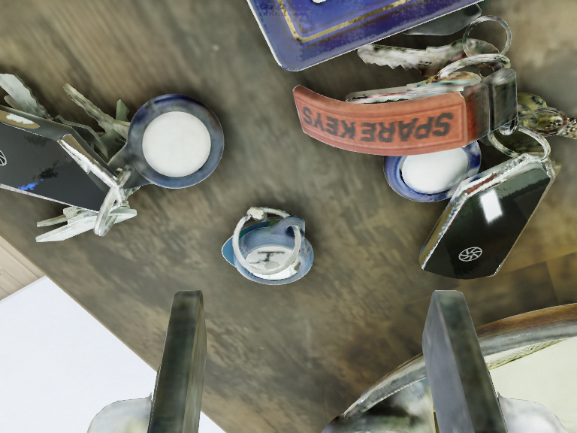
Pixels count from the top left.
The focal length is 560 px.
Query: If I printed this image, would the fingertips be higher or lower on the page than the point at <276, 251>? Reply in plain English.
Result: In the image, the fingertips appear lower than the point at <276, 251>.
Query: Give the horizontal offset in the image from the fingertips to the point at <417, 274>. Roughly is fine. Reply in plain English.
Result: 0.06 m to the right or so.
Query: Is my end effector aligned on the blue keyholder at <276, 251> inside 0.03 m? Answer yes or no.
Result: No
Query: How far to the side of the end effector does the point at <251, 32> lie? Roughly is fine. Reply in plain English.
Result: About 0.02 m to the left.
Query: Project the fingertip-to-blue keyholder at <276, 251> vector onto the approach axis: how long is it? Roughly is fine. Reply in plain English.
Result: 0.09 m more.
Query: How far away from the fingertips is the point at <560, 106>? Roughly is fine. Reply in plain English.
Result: The gap is 0.14 m.
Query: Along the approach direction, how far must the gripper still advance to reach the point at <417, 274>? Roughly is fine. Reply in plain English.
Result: 0.10 m more.
